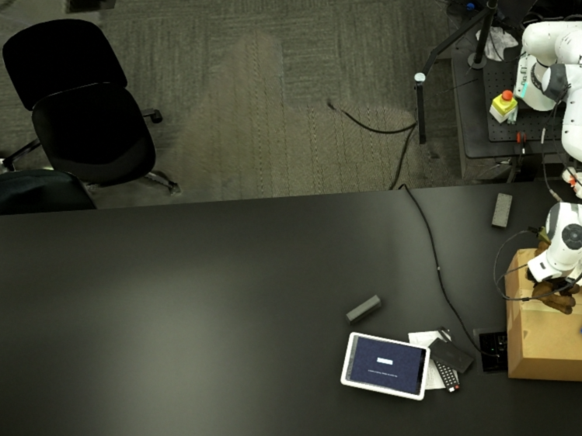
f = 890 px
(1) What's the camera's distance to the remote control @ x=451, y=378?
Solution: The remote control @ x=451, y=378 sits about 2.91 m away.
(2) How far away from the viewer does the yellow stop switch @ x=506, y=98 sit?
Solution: Roughly 3.01 m from the viewpoint.
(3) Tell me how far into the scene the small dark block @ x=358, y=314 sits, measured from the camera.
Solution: Around 2.97 m.
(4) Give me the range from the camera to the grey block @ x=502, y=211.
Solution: Roughly 3.12 m from the viewpoint.
